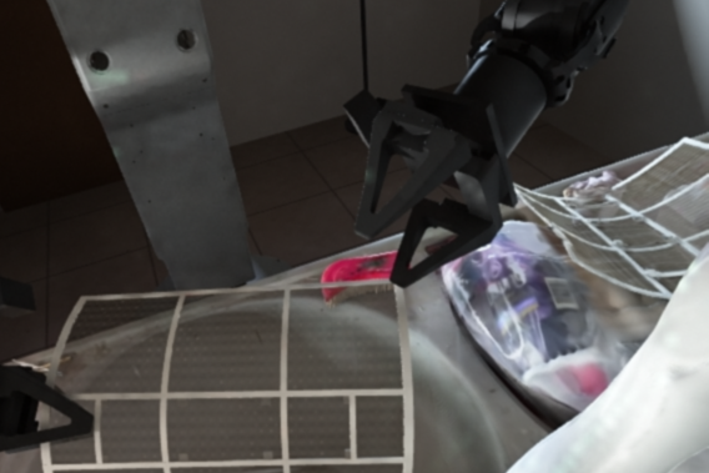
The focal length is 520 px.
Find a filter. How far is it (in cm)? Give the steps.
Pixel: (174, 407)
Opposite edges: (93, 416), (412, 398)
Apparent size = sqrt((412 - 93)**2 + (416 - 398)**2) = 320 px
True size ~ 25.0 cm
Depth = focal length * true size / apparent size = 520 * 25.0 / 320 = 40.6 cm
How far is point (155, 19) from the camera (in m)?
0.688
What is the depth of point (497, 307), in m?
0.511
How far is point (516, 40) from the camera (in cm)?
34.1
